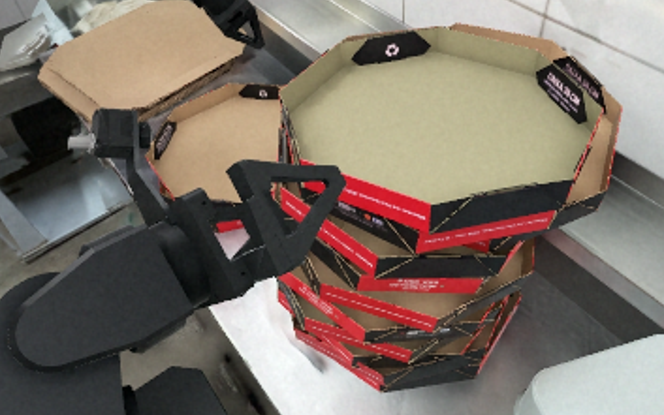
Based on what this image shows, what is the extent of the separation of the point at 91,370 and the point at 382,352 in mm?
487

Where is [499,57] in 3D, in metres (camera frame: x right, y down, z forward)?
(0.234, -0.210, 0.725)

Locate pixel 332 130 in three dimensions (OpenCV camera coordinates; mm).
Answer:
(1, -94, 646)

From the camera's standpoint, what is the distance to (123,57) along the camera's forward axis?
140.1 centimetres

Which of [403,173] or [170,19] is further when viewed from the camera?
[170,19]

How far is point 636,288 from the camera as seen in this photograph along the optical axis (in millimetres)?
713

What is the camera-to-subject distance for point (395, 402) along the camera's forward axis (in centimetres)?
80.8

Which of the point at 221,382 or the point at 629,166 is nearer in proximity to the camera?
the point at 629,166

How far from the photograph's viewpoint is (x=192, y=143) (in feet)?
3.799

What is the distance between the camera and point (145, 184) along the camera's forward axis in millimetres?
324

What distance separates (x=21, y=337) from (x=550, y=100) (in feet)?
2.051

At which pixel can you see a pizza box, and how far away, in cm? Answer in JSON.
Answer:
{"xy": [480, 158], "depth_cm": 58.8}

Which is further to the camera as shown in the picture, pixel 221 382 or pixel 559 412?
pixel 221 382

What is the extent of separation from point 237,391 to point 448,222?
1.445 meters

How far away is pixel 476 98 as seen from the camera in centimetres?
68.0

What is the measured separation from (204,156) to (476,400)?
2.308ft

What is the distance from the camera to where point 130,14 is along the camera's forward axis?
5.082 ft

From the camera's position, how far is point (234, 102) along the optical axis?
1240 mm
